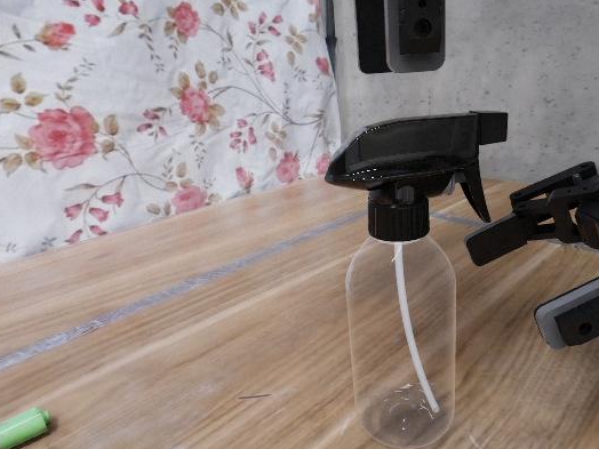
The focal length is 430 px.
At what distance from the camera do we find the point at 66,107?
0.626 metres

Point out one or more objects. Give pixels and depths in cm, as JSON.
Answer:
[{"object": "black spray cap", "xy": [430, 155], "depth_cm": 20.2}, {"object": "clear spray bottle", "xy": [417, 298], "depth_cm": 20.4}]

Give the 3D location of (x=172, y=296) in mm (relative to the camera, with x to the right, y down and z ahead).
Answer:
(-125, 72, 460)

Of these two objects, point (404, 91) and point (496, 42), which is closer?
point (496, 42)

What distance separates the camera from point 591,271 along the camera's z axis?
39.9 cm

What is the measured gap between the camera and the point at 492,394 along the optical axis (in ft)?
0.884

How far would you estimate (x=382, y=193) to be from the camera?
20.5cm

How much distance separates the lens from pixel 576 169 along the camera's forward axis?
27.3cm

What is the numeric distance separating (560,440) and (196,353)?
0.262 metres

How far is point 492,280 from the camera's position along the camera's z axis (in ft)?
1.336

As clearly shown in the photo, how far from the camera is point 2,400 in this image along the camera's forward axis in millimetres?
339

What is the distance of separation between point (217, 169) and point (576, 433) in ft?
2.177

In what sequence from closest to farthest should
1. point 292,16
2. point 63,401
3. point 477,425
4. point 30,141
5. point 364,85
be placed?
point 477,425 < point 63,401 < point 30,141 < point 292,16 < point 364,85

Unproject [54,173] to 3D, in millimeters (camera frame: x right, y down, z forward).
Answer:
(-323, -70, 628)

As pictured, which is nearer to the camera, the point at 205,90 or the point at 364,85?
the point at 205,90

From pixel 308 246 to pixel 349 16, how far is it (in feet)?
2.027

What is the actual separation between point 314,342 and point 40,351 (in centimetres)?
23.0

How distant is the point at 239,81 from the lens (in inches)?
30.90
